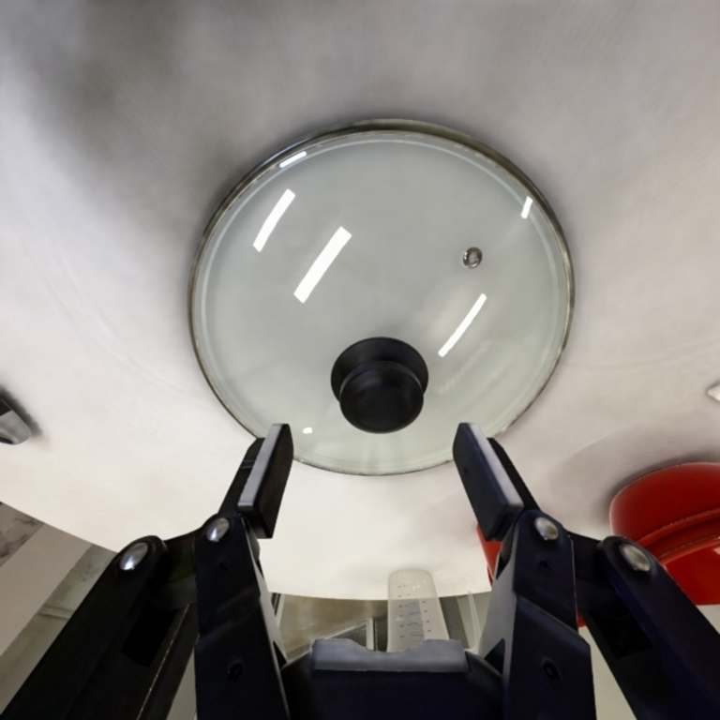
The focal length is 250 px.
1. Would the tool's pointing direction hit within 2 inches of the glass lid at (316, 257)?
no
2. If the hand keeps moving straight where it points, how far until the fingertips are level with the glass lid (inches)? Answer in a sentence.
Moving straight along its axis, the tool tip reaches the level of the glass lid after 1.8 inches.
3. What left-right and up-down translation of the end effector aligns it with pixel (67, 80), leaving depth alone (inches)? Answer in a sentence.
In the wrist camera view, aligning the jaws with pixel (67, 80) takes a move of 5.4 inches left and 5.4 inches up.
4. How far is pixel (646, 379) in front of your fingers, counting only the gripper's forward direction (inches)? Answer in a sentence.
The forward distance from the fingertips along the gripper's axis to pixel (646, 379) is 2.7 inches.
5. How far forward must the end effector still travel before its fingertips draw level with pixel (67, 80) (inches)? Answer in a sentence.
The approach depth from the fingertips to pixel (67, 80) is about 2.8 inches.
6. If the gripper were to line up with pixel (171, 80), would it shift left or right? Answer in a sentence.
Pixel (171, 80) lies to the gripper's left.
